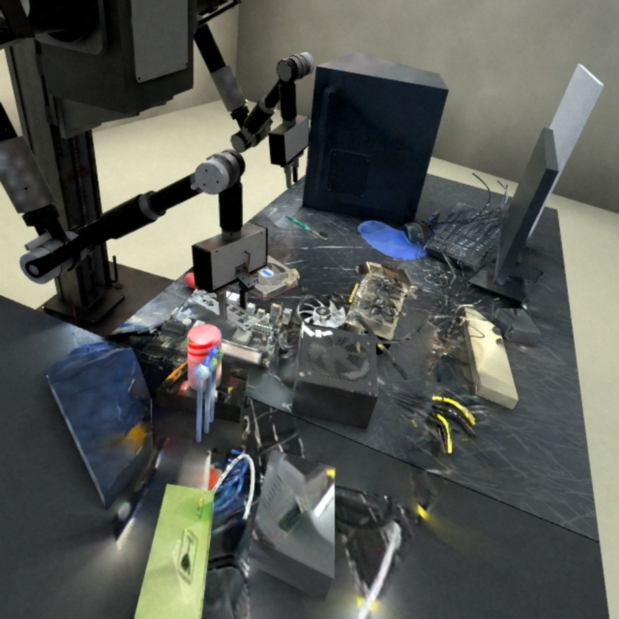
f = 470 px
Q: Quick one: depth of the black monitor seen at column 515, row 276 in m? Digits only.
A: 1.36
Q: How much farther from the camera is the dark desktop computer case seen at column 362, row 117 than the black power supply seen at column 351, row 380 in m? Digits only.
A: 0.54
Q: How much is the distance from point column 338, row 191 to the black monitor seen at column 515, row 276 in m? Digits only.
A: 0.59
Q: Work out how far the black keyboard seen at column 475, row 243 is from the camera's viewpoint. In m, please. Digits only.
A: 1.48
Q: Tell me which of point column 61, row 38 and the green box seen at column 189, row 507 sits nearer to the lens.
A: green box seen at column 189, row 507
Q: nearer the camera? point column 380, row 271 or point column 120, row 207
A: point column 120, row 207
